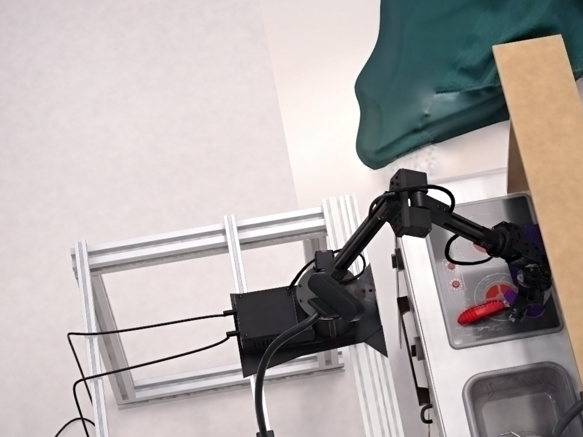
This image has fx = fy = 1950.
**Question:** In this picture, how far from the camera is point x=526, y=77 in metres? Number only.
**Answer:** 3.01

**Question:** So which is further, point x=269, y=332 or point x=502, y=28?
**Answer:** point x=502, y=28

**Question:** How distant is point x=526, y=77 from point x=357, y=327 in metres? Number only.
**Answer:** 0.51

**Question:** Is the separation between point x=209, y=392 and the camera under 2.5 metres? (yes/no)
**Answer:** no

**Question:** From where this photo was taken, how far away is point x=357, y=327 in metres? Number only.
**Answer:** 3.21

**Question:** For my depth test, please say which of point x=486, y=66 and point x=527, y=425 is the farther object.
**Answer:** point x=486, y=66

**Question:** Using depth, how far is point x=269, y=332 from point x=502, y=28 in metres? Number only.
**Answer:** 1.19

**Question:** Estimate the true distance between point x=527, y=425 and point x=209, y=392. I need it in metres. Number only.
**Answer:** 0.81

